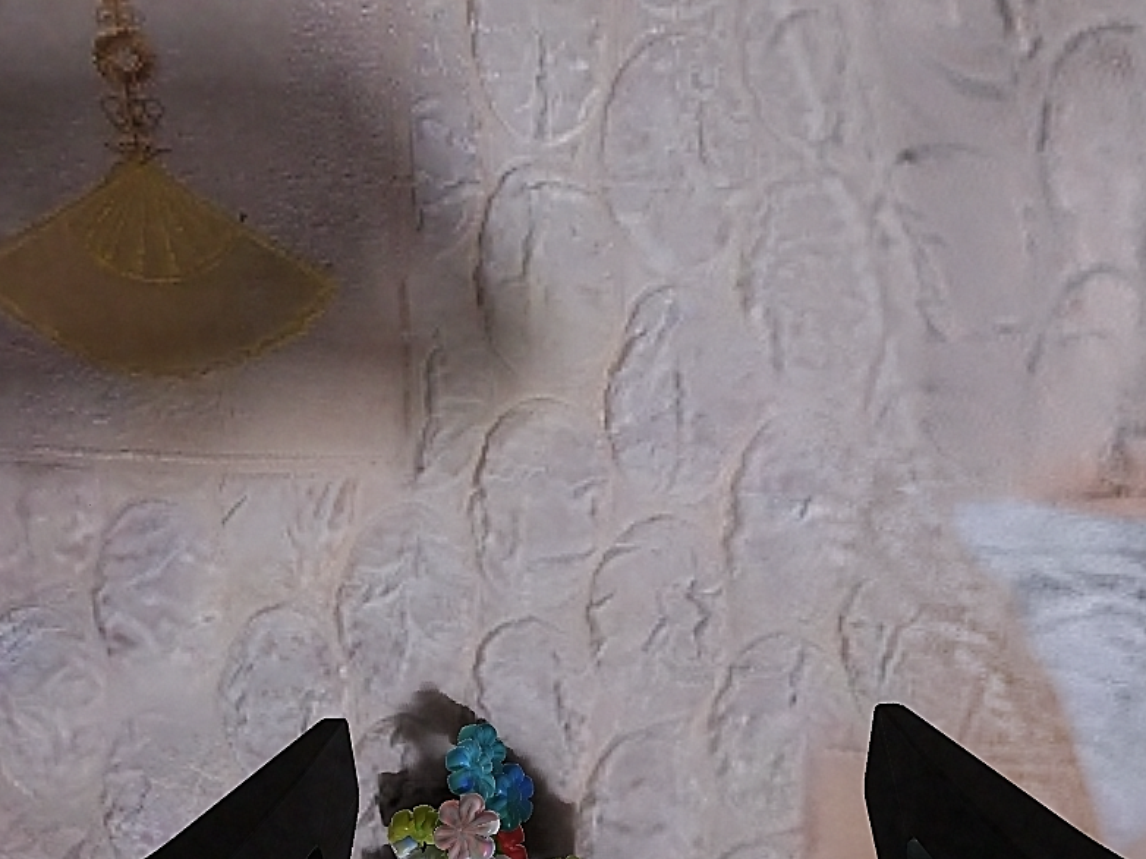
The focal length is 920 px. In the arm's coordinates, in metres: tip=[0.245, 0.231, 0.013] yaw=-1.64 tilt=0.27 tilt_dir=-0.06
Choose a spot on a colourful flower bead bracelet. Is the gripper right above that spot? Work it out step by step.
Colourful flower bead bracelet: pixel (493, 808)
Where the gripper would land: (603, 556)
Offset right in the picture ≈ -0.024 m
Offset up in the picture ≈ -0.050 m
Picture right, in the arm's axes = (cos(yaw), sin(yaw)) = (cos(-1.64), sin(-1.64)) = (-0.069, -0.998)
Picture up, in the arm's axes = (-sin(yaw), cos(yaw)) = (0.998, -0.069)
Move = offset right · picture right + offset up · picture up = -0.024 · (-0.069, -0.998) + (-0.050) · (0.998, -0.069) = (-0.048, 0.027) m
New position = tip + move = (0.245, 0.231) + (-0.048, 0.027) = (0.197, 0.258) m
Length of the move = √((-0.048)² + 0.027²) = 0.055 m
Lined up (within 0.02 m)? 0.055 ≥ 0.02, so no
